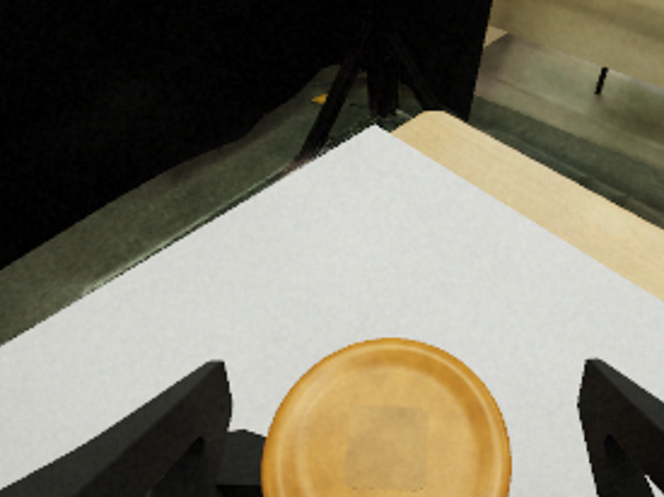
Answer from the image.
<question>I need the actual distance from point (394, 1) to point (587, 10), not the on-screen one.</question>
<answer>0.57 m</answer>
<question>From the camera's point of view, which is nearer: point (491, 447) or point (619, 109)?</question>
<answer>point (491, 447)</answer>
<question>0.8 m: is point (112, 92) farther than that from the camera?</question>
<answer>yes</answer>
